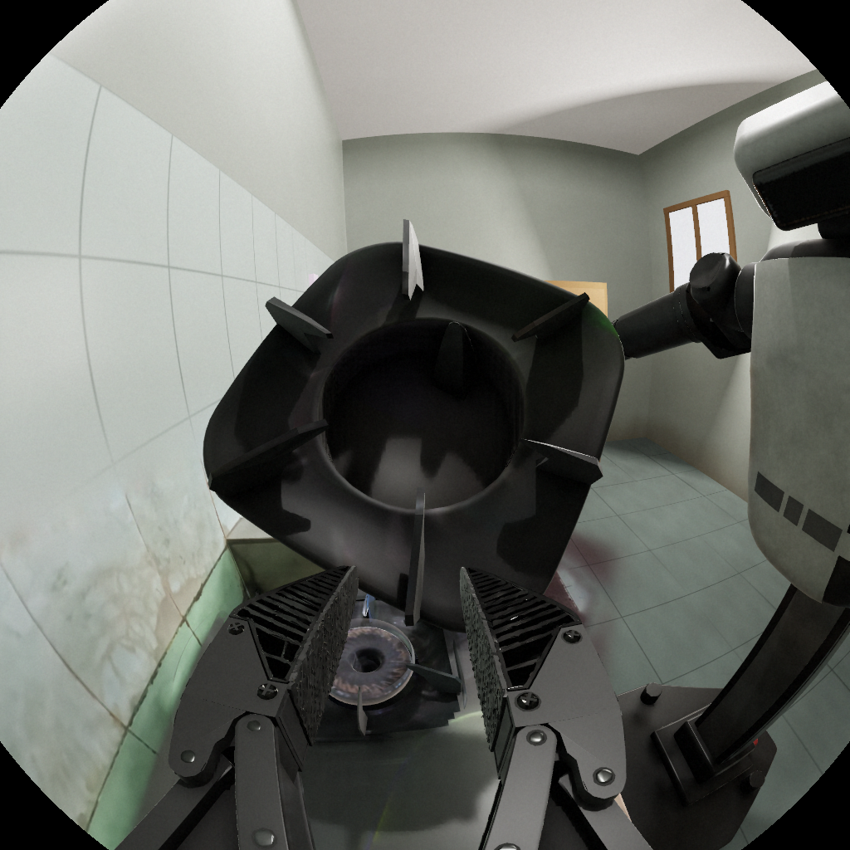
the pan support at column 315, row 457 offset above or below gripper aim (wrist camera) (mm; positive means up)	+24
the spot at column 446, row 701 offset above or below gripper aim (wrist camera) (mm; use signs: + is up)	-271
the spot at column 432, row 639 offset above or below gripper aim (wrist camera) (mm; count up as positive)	-262
the spot at column 375, row 662 offset above or below gripper aim (wrist camera) (mm; positive means up)	-280
the pan support at column 315, row 457 distance from lens (mm)	210
the spot at column 432, row 639 along-axis offset from the jaw tips (mm)	240
the pan support at column 315, row 457 left/right of gripper	left
approach-axis distance from fingertips to the spot at column 375, row 662 (mm)	212
